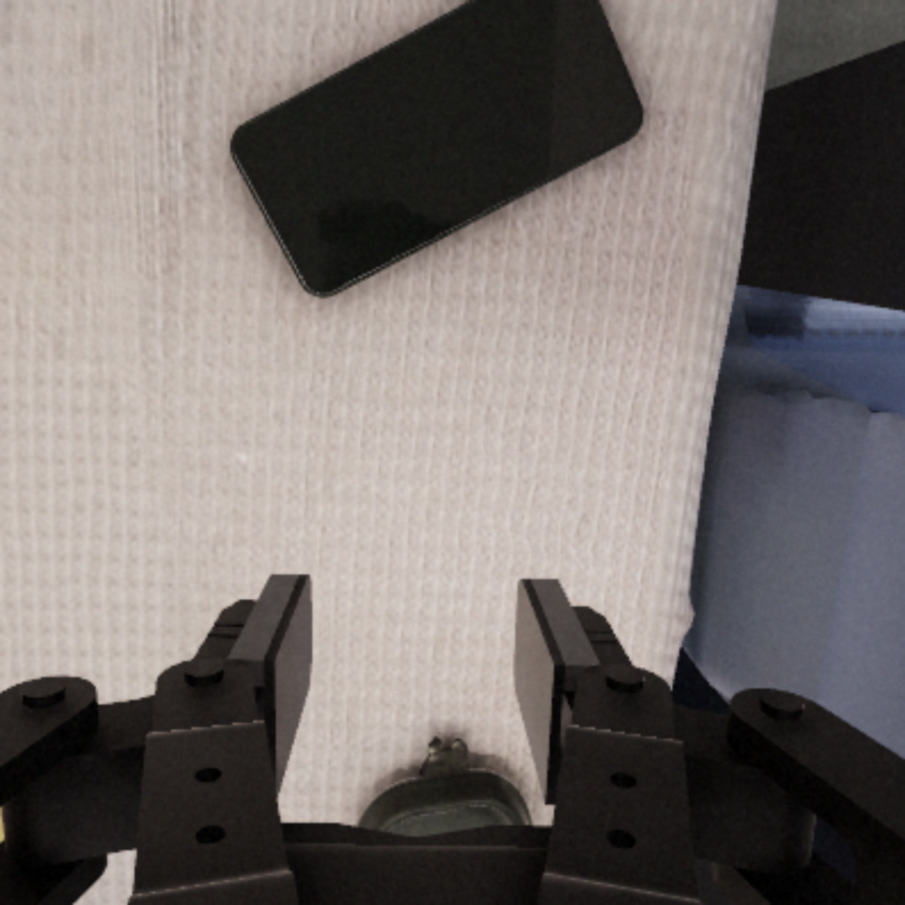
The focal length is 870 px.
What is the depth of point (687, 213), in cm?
36.9
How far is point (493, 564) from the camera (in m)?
0.406
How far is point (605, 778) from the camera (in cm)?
8.4
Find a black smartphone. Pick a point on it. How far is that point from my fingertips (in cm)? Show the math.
Where the fingertips would meet: pixel (413, 639), depth ≈ 15.3 cm
Black smartphone: pixel (498, 133), depth ≈ 34.9 cm
Forward = object depth − fingertip depth = 34.9 − 15.3 = 19.6 cm
Right of the fingertips ≈ 3.1 cm
Down from the fingertips ≈ -16.2 cm
Straight-line distance = √(forward² + right² + down²) = √(19.6² + 3.1² + (-16.2)²) = 25.6 cm
